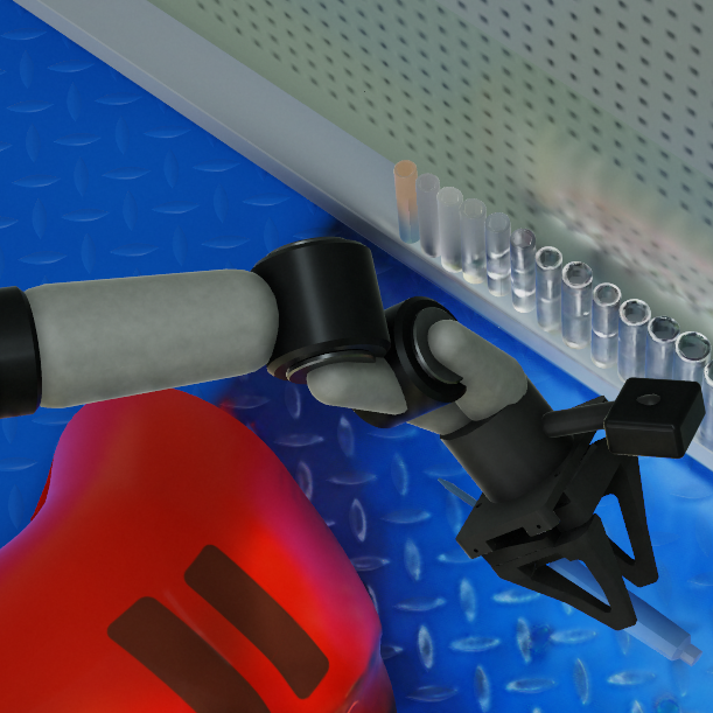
From where the picture was taken, the red motorcycle body panel at pixel (x=256, y=710) is about 1.7 m away.
From where the picture was taken, the surface at (x=544, y=469) is about 1.6 m away.
From where the picture was taken, the surface at (x=700, y=656) is about 1.8 m away.
From where the picture was taken, the surface at (x=79, y=424) is about 1.9 m away.
From where the picture was taken, the surface at (x=316, y=260) is about 1.5 m away.
From where the picture was taken, the surface at (x=191, y=679) is about 1.7 m away.
Looking through the camera, the surface at (x=70, y=350) is about 1.4 m away.
